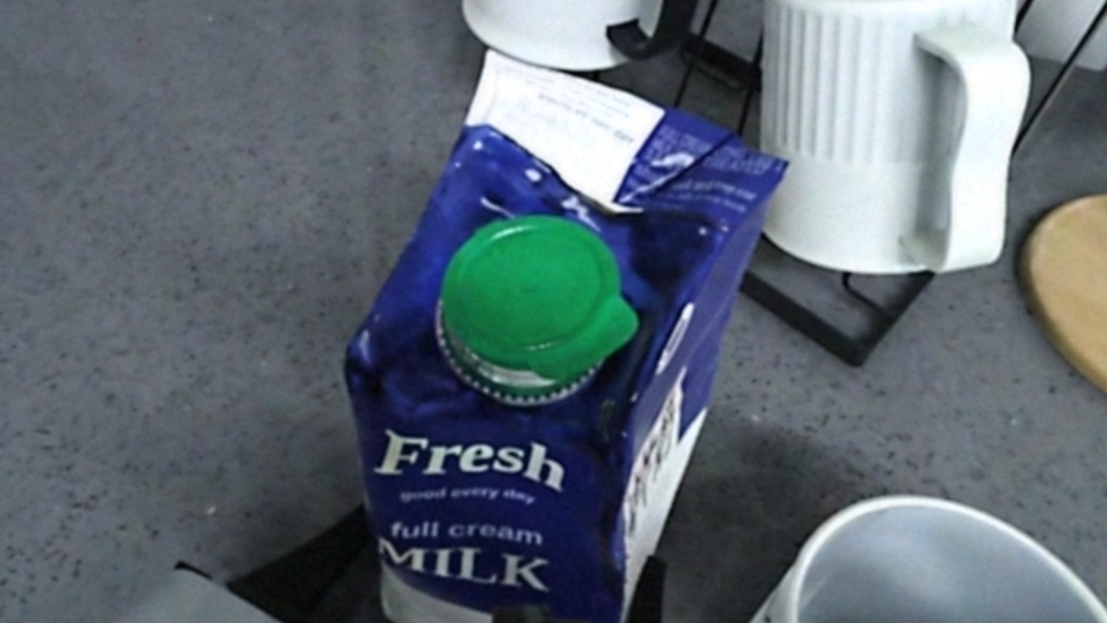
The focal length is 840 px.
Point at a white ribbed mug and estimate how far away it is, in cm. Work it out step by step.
Location: (872, 44)
Edges: (761, 104), (1023, 104)
Apparent size = 1023 − 761 = 262 px
Actual size ≈ 8.6 cm
Distance = focal length × actual size / apparent size = 840 × 8.6 / 262 = 27.6 cm
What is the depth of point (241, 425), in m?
0.340
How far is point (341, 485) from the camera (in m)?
0.323
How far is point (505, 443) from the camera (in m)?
0.155
